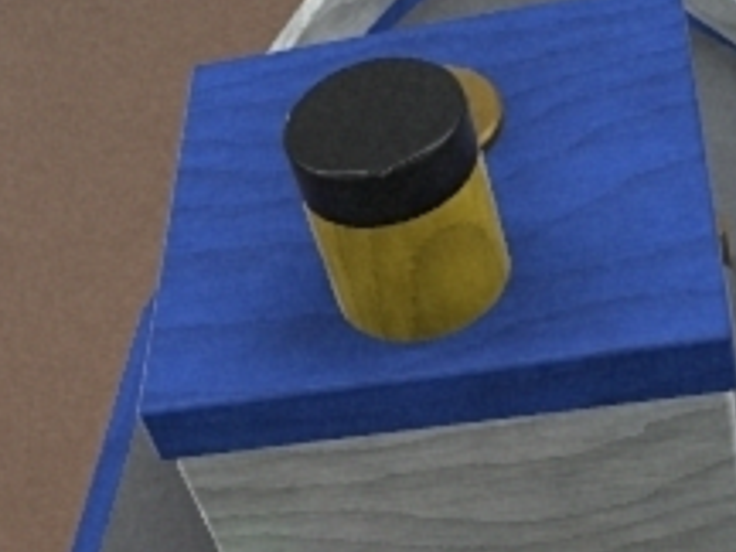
What depth would a depth sensor at the camera report for pixel <373, 335> in cm? Tell me briefly. -> About 17.4 cm.
what is distance of pixel <35, 471> to the camera
Report lengths in cm. Tell me briefly. -> Looks like 53.3 cm.
I want to know how far the boat superstructure at <485, 253> is from the camera. Report lengths in cm. Tell me briefly. -> It's 17.0 cm away.
What is the distance between pixel <35, 471> and pixel <117, 189>, measured point to point in cm? Tell me briefly. -> roughly 12.2 cm
depth of pixel <117, 189>
Report lengths in cm. Tell me briefly. -> It's roughly 61.8 cm from the lens.
I'd like the distance from the camera to pixel <393, 478>. Report lengths in cm. Tell me briefly. -> About 18.1 cm from the camera.
